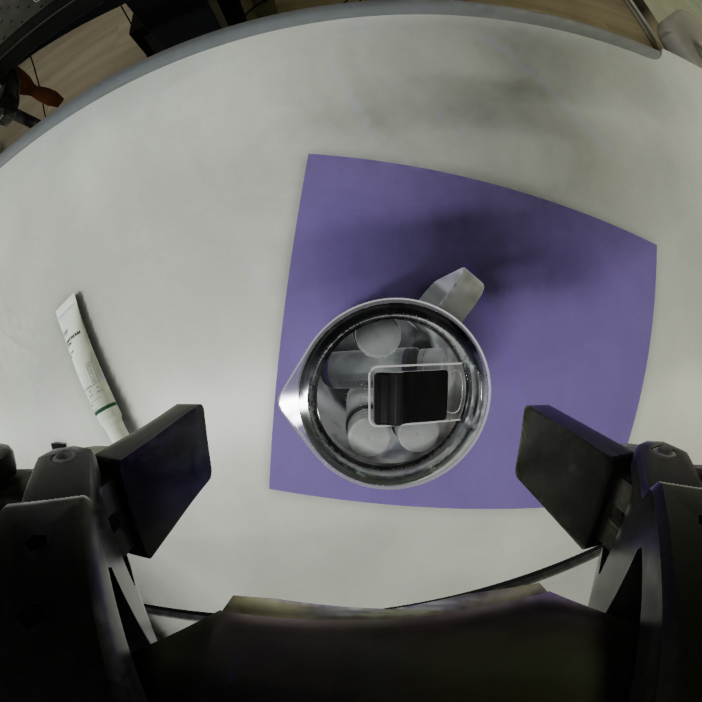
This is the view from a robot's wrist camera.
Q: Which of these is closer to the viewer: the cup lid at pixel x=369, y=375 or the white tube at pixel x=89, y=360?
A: The cup lid is closer to the camera.
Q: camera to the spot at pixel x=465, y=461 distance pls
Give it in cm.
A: Close to 25.5 cm.
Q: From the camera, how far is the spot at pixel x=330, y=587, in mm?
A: Roughly 276 mm from the viewpoint.
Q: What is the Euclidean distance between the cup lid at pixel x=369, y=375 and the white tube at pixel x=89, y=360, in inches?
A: approx 9.6 in
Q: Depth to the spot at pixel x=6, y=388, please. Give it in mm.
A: It's about 256 mm away.
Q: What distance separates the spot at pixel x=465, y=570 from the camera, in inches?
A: Somewhere near 10.8 in.
